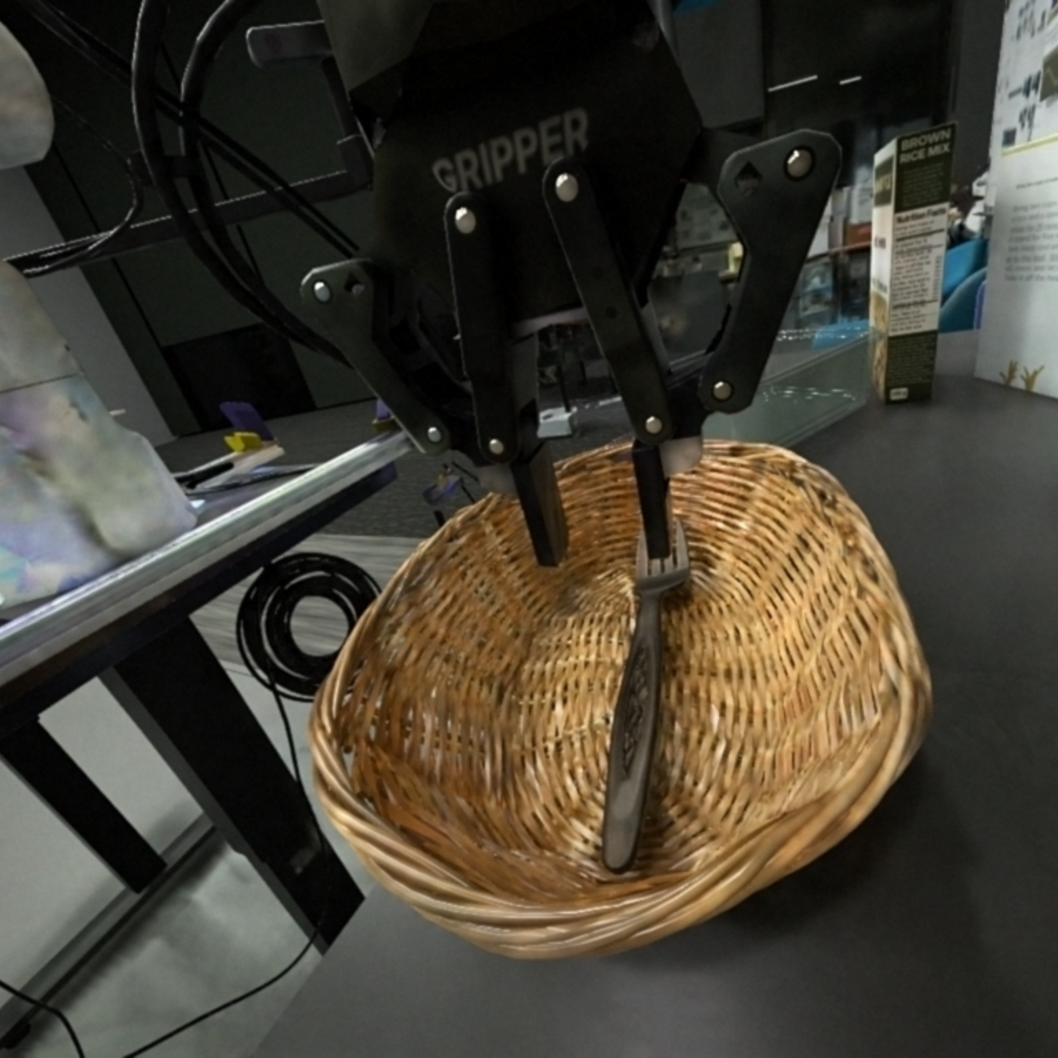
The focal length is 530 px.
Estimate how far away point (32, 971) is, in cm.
105.1
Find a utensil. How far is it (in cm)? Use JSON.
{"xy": [633, 706], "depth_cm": 16.4}
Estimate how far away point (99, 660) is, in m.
0.377
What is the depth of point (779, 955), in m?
0.116
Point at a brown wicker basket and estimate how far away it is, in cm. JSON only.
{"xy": [514, 872], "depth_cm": 10.9}
